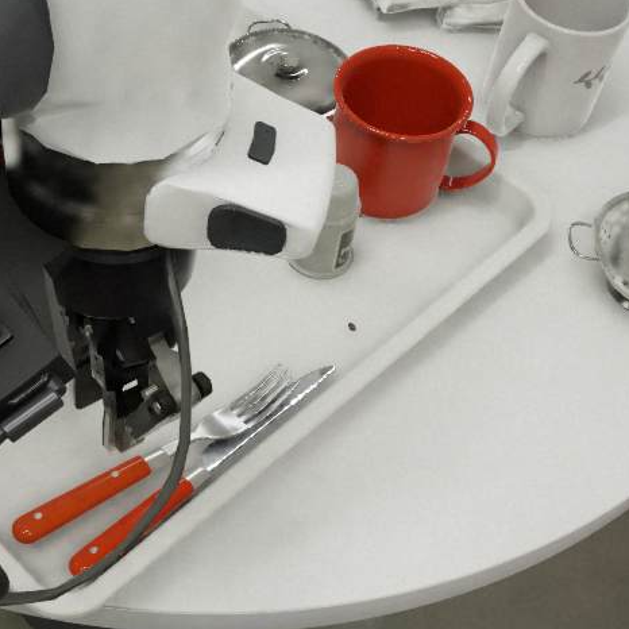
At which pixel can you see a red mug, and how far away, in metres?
(415, 112), 0.872 metres

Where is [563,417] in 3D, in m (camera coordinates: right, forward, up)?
(0.152, 0.774, -0.064)

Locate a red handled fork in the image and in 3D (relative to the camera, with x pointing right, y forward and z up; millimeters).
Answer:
[53,510], at (-144, 660, -108)

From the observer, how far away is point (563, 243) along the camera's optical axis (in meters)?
0.868

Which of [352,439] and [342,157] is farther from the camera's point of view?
[342,157]

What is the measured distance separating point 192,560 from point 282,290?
0.667ft

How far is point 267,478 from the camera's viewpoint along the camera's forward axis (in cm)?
71.5

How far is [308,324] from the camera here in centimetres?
78.5

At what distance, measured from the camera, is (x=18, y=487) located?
0.680m

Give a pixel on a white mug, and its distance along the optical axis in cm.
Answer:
(567, 47), 86.4 cm

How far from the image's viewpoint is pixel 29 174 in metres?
0.456

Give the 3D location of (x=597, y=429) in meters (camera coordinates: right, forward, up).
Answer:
(0.172, 0.772, -0.072)

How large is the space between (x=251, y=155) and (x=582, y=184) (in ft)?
1.596

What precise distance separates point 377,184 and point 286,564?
27.1 cm

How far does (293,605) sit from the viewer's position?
666mm

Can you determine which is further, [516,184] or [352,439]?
[516,184]

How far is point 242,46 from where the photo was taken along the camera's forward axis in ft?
2.888

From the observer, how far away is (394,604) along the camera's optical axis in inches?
27.18

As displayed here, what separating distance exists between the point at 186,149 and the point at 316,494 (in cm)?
31.8
